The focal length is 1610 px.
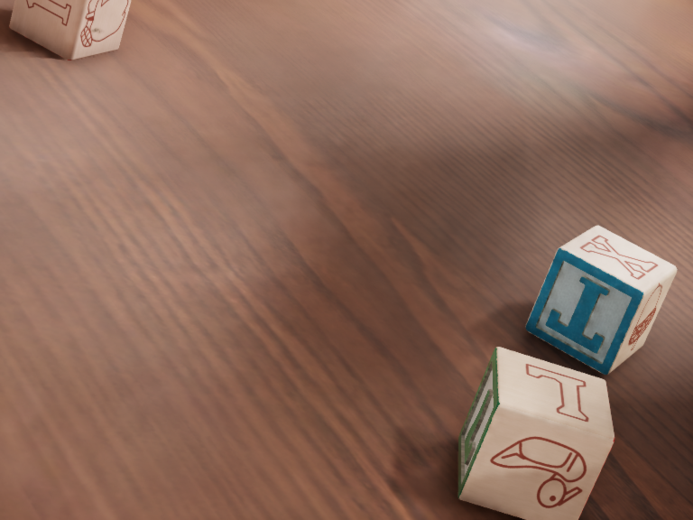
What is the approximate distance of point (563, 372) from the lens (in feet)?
1.333

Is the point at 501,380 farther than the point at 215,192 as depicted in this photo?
No

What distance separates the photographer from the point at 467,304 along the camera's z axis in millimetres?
492

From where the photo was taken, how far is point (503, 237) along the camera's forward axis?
0.544 m

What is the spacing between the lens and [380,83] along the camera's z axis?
641 mm

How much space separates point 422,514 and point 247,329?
0.264ft

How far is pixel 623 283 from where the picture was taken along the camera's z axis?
46.8cm

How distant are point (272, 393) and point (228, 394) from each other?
0.043 feet

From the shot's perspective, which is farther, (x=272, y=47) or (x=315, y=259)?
(x=272, y=47)

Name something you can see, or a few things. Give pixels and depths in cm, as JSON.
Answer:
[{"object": "white block", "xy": [537, 423], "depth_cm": 38.4}]

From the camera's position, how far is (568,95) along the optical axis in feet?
2.302

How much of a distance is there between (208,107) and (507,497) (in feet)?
0.729

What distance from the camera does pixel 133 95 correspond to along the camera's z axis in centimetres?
55.3

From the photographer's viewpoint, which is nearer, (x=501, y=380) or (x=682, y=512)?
(x=501, y=380)

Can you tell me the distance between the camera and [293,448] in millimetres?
393

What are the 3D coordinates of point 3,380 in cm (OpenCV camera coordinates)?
(-8.1, 2.8, 38.0)

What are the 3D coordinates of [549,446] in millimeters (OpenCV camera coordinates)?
(49, 45, 386)

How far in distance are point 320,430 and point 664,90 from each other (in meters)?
0.400
